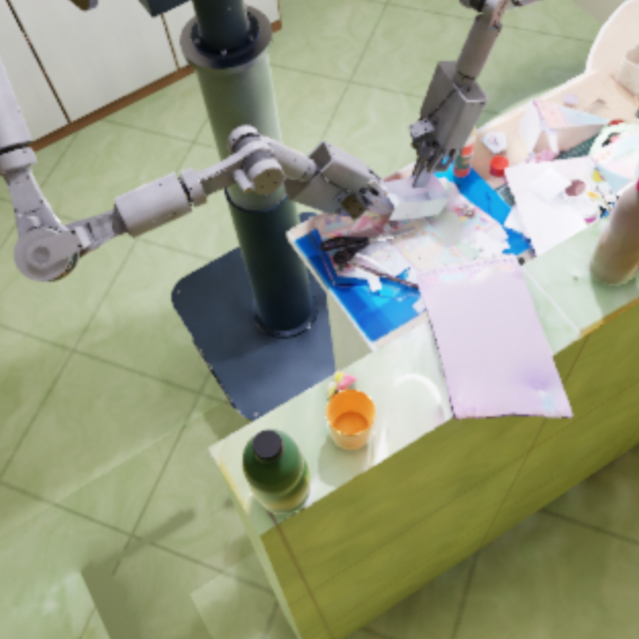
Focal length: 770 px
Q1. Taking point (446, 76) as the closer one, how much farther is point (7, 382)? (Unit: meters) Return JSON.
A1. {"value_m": 1.27}

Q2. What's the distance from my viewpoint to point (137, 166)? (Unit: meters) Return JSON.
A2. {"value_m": 2.79}

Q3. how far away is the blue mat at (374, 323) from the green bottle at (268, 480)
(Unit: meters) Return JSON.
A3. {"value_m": 0.50}

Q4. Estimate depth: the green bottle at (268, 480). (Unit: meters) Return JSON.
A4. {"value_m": 0.78}

